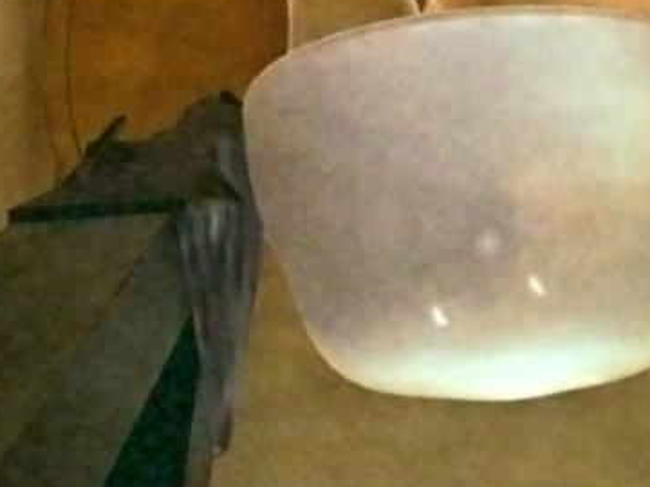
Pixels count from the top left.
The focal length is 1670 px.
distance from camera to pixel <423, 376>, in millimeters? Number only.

123

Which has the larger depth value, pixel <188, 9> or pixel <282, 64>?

pixel <188, 9>

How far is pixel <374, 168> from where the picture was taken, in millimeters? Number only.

117

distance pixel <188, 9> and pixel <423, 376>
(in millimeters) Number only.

87

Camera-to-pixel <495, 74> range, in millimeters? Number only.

114

